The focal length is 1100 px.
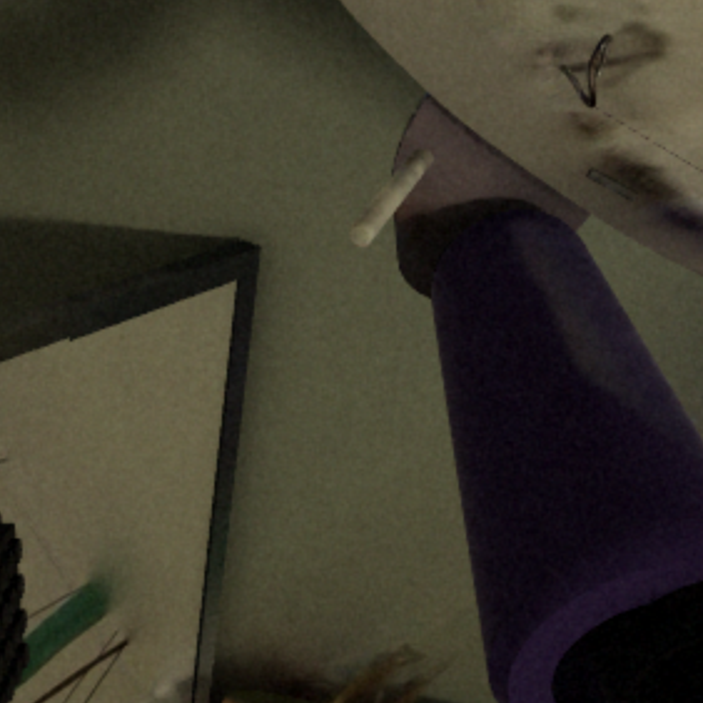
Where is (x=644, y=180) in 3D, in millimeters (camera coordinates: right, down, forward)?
(64, -37, 247)

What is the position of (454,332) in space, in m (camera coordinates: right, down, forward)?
(0.023, -0.004, 0.248)

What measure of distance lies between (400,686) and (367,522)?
4.82 inches

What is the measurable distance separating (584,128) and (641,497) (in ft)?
0.30

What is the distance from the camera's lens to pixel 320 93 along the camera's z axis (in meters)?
0.52

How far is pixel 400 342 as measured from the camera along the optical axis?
1.888 ft

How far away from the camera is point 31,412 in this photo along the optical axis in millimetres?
465

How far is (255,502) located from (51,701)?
155 millimetres

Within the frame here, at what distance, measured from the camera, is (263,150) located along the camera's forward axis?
1.767 feet

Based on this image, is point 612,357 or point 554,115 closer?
point 612,357

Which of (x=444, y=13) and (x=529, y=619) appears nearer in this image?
(x=529, y=619)

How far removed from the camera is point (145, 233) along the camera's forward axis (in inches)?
22.17

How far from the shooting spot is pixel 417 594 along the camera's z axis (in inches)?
25.36

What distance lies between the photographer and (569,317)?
23.2cm

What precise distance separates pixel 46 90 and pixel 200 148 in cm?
8.0

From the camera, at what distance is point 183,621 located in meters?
0.63

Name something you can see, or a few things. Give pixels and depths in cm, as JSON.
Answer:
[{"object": "purple hollow cylinder", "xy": [577, 656], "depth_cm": 22.3}]

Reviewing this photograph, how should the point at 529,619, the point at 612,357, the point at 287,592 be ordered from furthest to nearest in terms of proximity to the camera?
the point at 287,592, the point at 612,357, the point at 529,619
